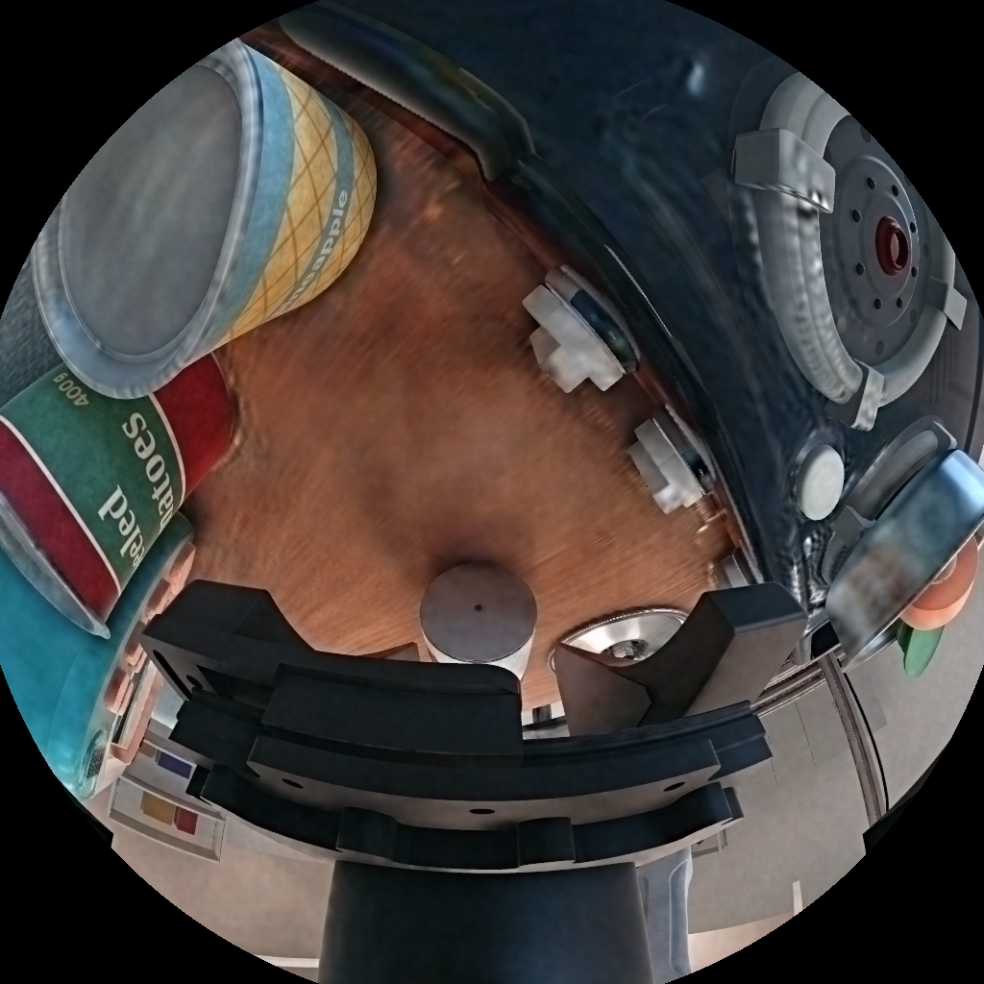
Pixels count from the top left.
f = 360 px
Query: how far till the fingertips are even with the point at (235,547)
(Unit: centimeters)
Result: 1.5 cm
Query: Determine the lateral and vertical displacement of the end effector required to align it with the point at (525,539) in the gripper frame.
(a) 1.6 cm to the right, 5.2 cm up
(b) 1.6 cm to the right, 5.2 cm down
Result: (a) 1.6 cm to the right, 5.2 cm up
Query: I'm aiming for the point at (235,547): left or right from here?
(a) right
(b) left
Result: (b) left
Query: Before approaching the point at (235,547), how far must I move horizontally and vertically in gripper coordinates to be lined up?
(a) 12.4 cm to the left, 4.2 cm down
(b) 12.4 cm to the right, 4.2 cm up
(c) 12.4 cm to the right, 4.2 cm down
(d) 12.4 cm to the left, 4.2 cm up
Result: (d) 12.4 cm to the left, 4.2 cm up
